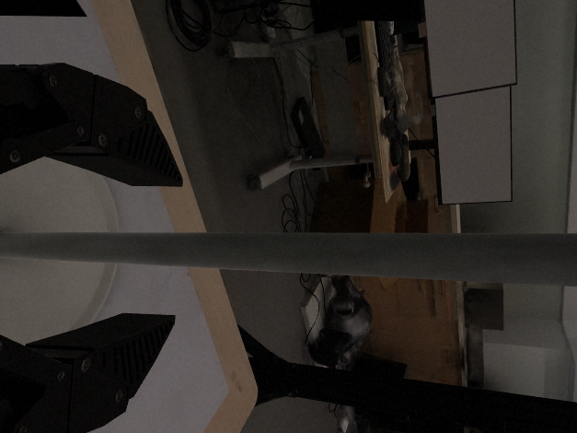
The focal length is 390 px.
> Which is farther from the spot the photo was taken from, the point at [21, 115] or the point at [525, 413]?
The point at [525, 413].
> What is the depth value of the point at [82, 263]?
Approximately 35 centimeters.
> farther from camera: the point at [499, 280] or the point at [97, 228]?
The point at [97, 228].
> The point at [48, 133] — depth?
Approximately 11 centimeters.
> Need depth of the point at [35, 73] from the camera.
Approximately 11 centimeters.
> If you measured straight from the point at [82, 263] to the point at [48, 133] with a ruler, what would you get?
Approximately 28 centimeters.
